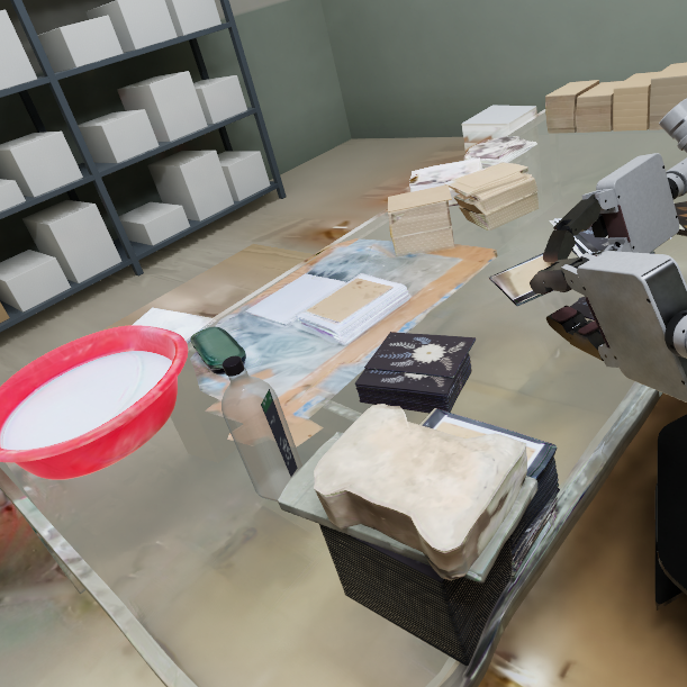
The picture puts the paving stone at 380,484 at a depth of 0.62m.
Comparing the translucent bottle at 259,445 with the red basin at 89,400, the object at greater depth is the red basin.
The point at 398,268 sits 1.54m from the camera.
Between the point at 440,339 and the point at 199,373, the object deeper in the scene is the point at 199,373.
Between the point at 283,381 and the point at 408,470, the lens is nearest to the point at 408,470.
